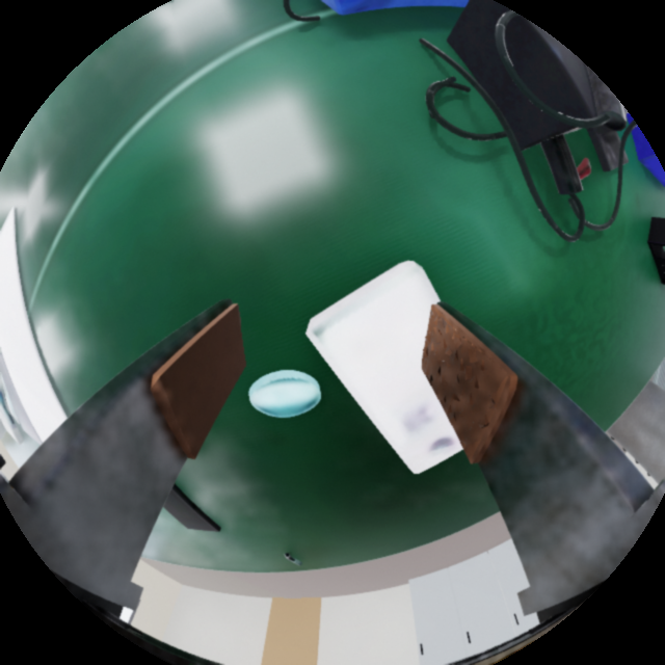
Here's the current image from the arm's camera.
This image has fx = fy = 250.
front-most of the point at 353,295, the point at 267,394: The point at 353,295
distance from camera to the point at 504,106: 9.9 cm
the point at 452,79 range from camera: 10.3 cm
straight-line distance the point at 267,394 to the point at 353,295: 9.9 cm
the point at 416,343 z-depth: 14.2 cm
